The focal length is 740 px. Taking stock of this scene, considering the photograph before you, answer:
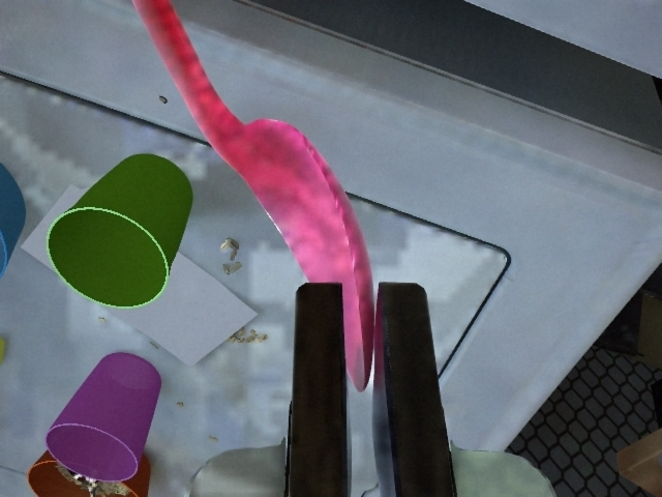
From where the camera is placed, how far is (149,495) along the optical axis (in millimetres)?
798

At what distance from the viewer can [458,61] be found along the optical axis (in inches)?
19.31

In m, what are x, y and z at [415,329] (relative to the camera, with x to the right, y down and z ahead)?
(0.011, 0.011, 0.101)

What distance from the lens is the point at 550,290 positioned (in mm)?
518

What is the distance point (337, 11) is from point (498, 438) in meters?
0.373

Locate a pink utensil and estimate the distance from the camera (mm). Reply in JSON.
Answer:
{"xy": [278, 147], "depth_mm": 140}

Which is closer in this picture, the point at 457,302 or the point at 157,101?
the point at 157,101

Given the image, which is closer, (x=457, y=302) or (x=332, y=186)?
(x=332, y=186)

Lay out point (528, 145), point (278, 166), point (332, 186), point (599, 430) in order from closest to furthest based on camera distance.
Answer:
point (332, 186) < point (278, 166) < point (528, 145) < point (599, 430)

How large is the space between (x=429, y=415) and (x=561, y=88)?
45.8 centimetres

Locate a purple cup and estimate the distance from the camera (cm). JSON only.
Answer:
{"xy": [99, 417], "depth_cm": 57.0}

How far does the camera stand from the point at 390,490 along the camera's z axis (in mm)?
89

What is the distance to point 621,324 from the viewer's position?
145.8cm

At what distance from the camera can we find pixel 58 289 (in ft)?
1.966

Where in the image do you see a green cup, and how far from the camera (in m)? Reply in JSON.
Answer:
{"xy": [101, 230], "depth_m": 0.503}

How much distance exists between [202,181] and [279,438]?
11.08 inches

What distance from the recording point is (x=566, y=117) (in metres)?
0.478

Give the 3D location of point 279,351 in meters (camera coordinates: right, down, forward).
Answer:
(-0.041, 0.083, 0.601)

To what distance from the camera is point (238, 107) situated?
467 mm

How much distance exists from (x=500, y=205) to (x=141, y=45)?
0.246 m
